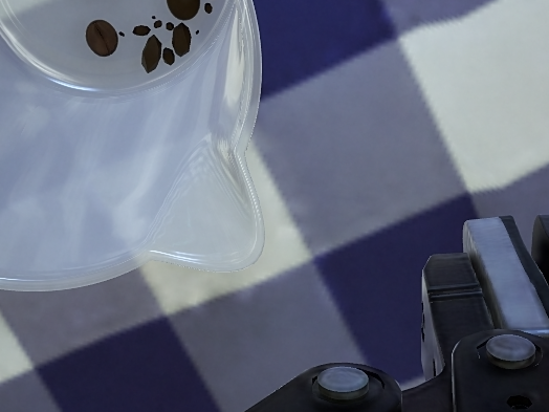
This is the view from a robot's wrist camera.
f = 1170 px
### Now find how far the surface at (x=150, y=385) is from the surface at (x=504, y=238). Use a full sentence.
The direct distance between the surface at (x=504, y=238) and the surface at (x=150, y=385) works out to 6.9 inches.

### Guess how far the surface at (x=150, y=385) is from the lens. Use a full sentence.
From the look of it, the surface at (x=150, y=385) is 12.3 inches from the camera.

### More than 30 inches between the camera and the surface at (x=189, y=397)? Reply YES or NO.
NO

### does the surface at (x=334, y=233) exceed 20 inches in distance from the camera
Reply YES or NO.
NO

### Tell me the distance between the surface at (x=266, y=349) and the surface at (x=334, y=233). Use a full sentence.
The actual distance between the surface at (x=266, y=349) and the surface at (x=334, y=233) is close to 1.5 inches.

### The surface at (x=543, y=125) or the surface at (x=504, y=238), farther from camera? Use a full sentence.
Looking at the surface at (x=543, y=125) and the surface at (x=504, y=238), the one further back is the surface at (x=543, y=125).

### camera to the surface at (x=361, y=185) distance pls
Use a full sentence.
In this image, the depth of the surface at (x=361, y=185) is roughly 11.4 inches.

